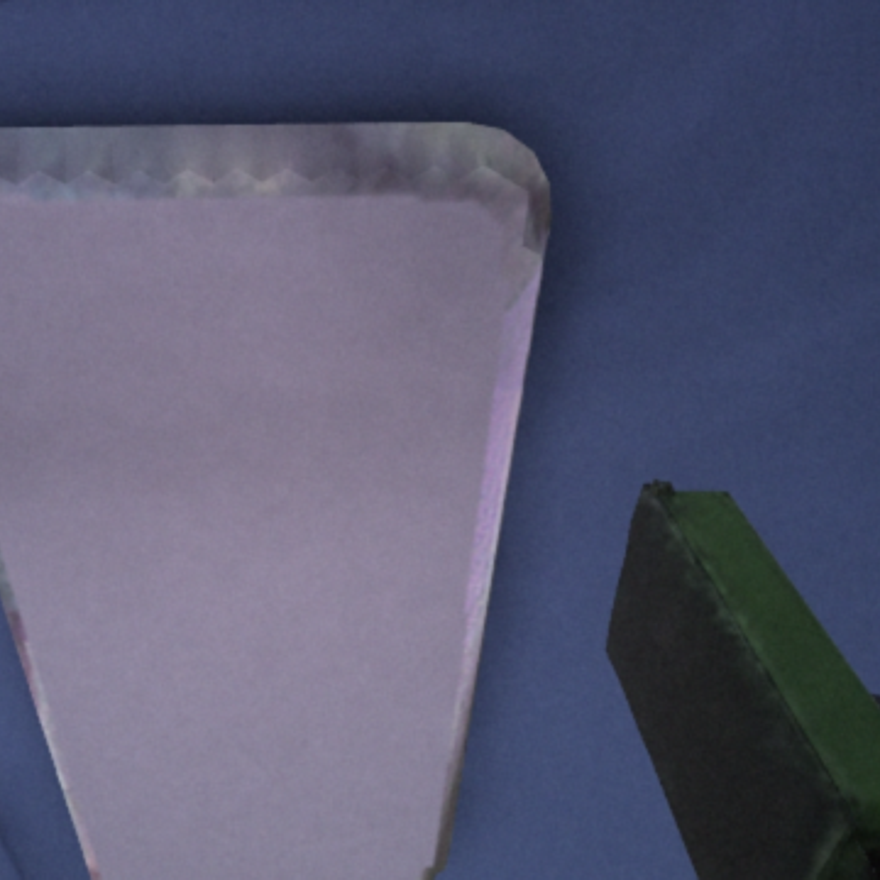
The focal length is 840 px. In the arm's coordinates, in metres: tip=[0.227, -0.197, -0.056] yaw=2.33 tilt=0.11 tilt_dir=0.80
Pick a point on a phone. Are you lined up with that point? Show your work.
Phone: at (323, 402)
Where the gripper would land: (236, 439)
Gap right in the image ≈ 0.011 m
Gap up in the image ≈ 0.006 m
Image right, in the arm's axes = (cos(yaw), sin(yaw)) = (cos(2.33), sin(2.33)) = (-0.688, 0.725)
Image up, in the arm's axes = (-sin(yaw), cos(yaw)) = (-0.725, -0.688)
Move = gap right · image right + gap up · image up = 0.011 · (-0.688, 0.725) + 0.006 · (-0.725, -0.688) = (-0.012, 0.004) m
New position = tip + move = (0.227, -0.197) + (-0.012, 0.004) = (0.215, -0.193) m
Length of the move = √((-0.012)² + 0.004²) = 0.013 m
Lined up (within 0.02 m)? 0.013 < 0.02, so yes
